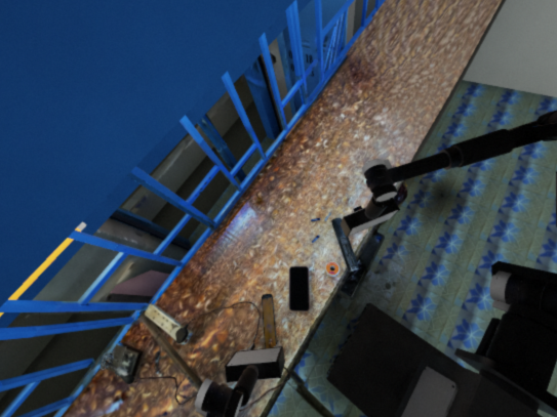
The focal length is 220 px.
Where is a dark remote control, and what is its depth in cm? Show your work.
Position in the image: (351, 260)
Edge pixels: (335, 218), (354, 270)
Span in pixels = √((354 - 335)² + (270 - 218)²) = 55 px
Actual span ≈ 22.3 cm
Distance = focal length × actual span / span in pixels = 220 × 22.3 / 55 = 89.2 cm
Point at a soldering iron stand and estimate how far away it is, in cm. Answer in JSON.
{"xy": [124, 352], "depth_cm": 85.9}
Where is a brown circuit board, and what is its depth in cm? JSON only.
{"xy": [269, 337], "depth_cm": 81.0}
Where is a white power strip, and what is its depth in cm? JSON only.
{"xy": [161, 318], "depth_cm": 90.5}
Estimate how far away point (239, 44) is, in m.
0.672
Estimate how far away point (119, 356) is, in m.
0.861
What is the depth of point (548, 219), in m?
1.674
